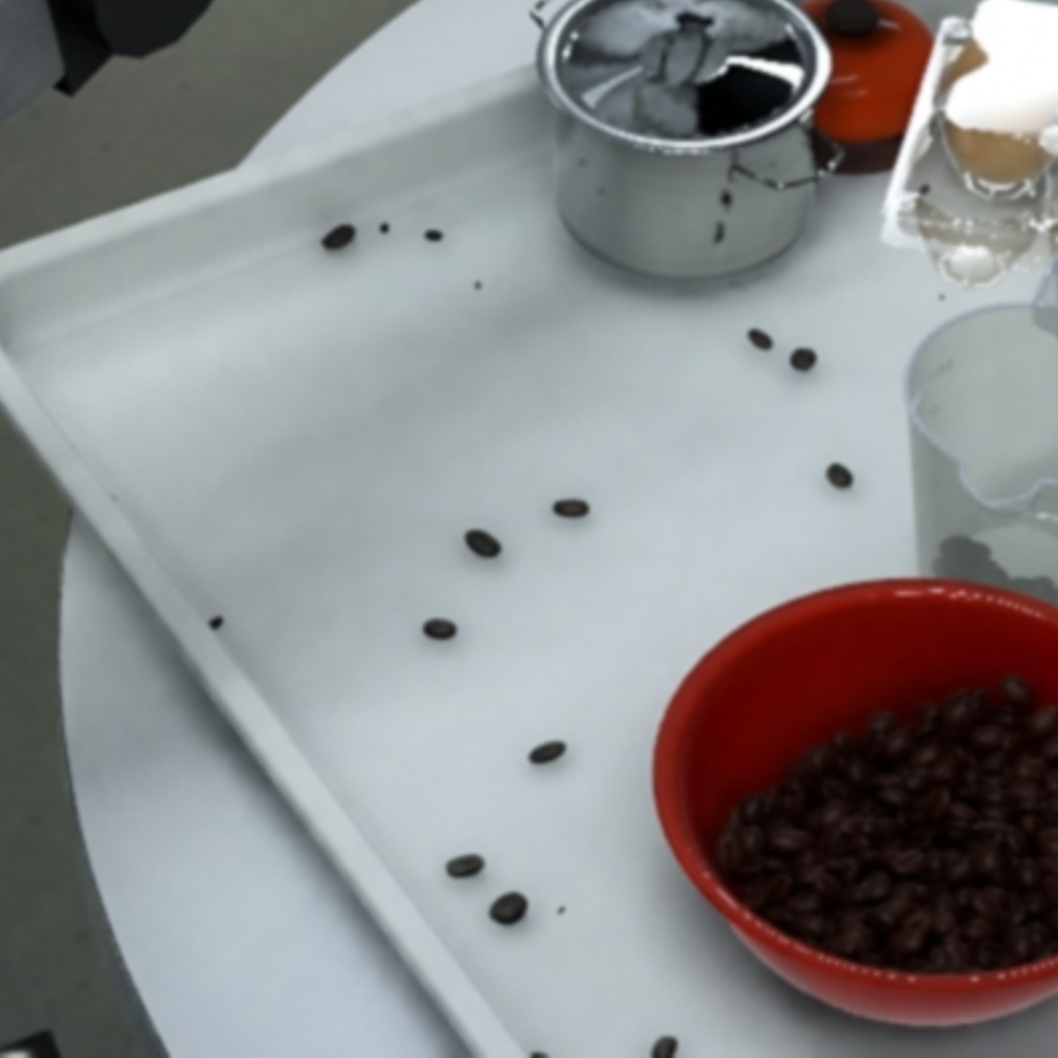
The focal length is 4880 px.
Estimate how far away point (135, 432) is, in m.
1.61
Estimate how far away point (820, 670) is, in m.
1.49
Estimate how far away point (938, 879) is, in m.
1.45
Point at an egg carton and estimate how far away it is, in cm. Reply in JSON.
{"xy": [992, 154], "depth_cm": 162.8}
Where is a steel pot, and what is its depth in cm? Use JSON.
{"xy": [681, 229], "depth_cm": 164.7}
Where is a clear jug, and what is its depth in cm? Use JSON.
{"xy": [995, 454], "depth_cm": 158.1}
